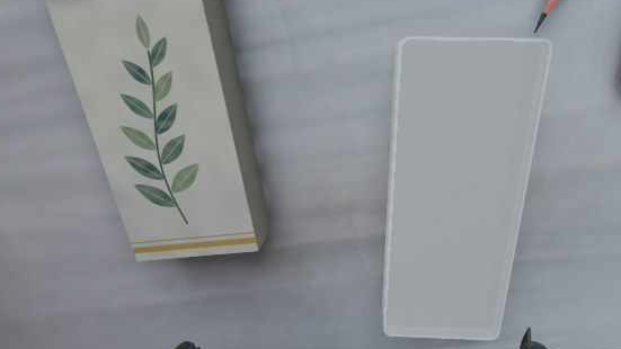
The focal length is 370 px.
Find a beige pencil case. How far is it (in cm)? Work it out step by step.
Pixel: (139, 11)
Edges: (64, 53), (227, 19)
Size in pixels = √((227 − 64)² + (53 − 19)²) = 167 px
True size ≈ 7.5 cm
Distance from the camera = focal length × true size ÷ size in pixels = 370 × 7.5 ÷ 167 = 16.6 cm
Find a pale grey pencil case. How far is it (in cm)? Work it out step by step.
Pixel: (459, 258)
Edges: (458, 338), (474, 37)
Size in pixels = √((474 − 458)² + (338 − 37)²) = 301 px
True size ≈ 16.5 cm
Distance from the camera = focal length × true size ÷ size in pixels = 370 × 16.5 ÷ 301 = 20.3 cm
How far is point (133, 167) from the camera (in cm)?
18.7
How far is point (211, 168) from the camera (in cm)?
18.6
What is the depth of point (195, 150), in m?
0.183
